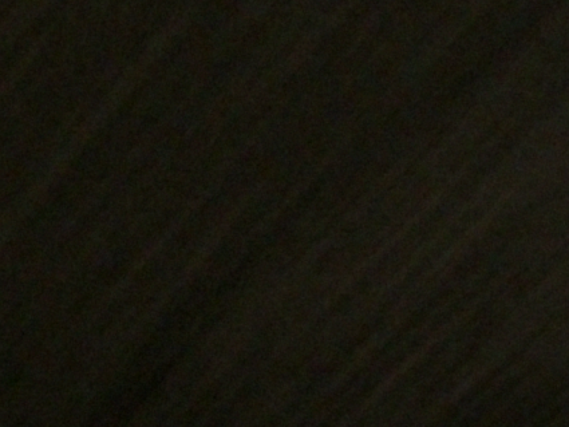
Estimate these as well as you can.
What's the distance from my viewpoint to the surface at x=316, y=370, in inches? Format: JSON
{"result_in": 6.7}

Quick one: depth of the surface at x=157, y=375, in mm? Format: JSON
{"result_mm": 172}

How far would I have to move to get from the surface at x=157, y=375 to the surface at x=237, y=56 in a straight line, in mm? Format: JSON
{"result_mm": 42}

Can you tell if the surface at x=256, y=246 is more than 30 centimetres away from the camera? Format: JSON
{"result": false}

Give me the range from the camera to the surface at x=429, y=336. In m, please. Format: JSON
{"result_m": 0.168}

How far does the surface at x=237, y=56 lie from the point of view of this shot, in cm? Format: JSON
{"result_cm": 15.3}

